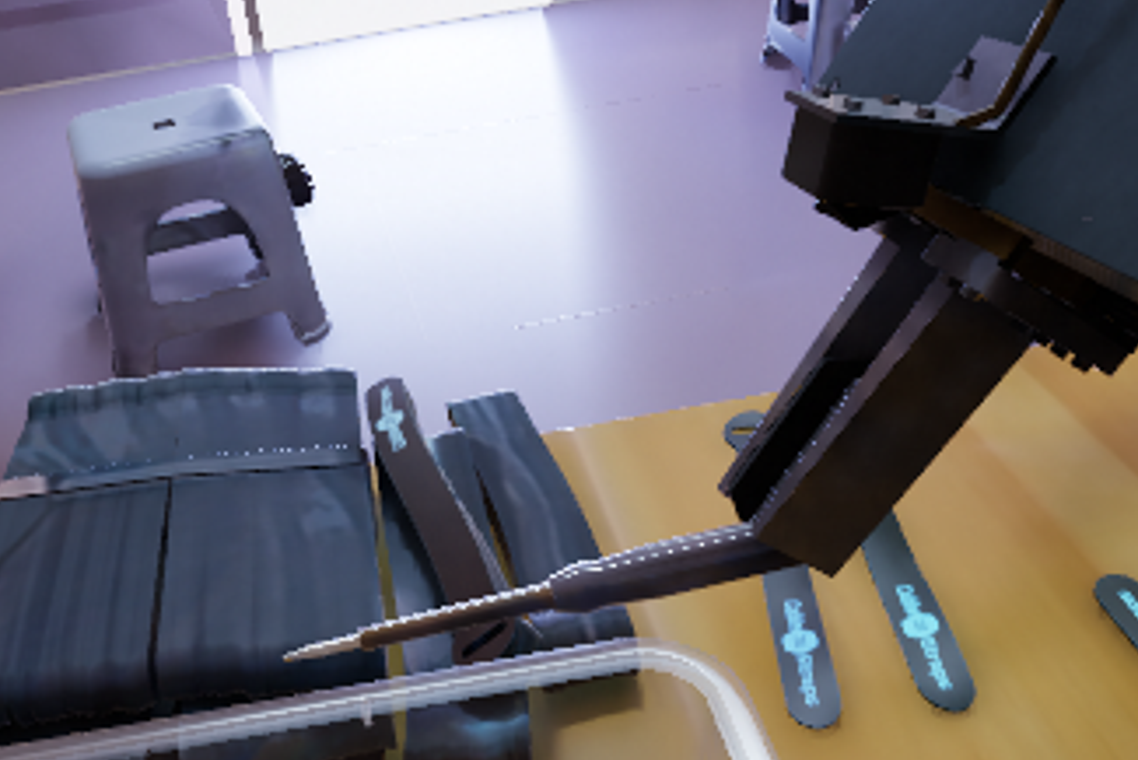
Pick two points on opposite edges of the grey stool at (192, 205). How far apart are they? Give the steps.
True size ≈ 34.4 cm
Endpoints: (170, 94), (217, 327)
Size in the image = √((217 − 170)² + (327 − 94)²) = 238 px
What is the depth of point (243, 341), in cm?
182.5
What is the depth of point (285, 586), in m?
0.446
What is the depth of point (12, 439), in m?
1.672
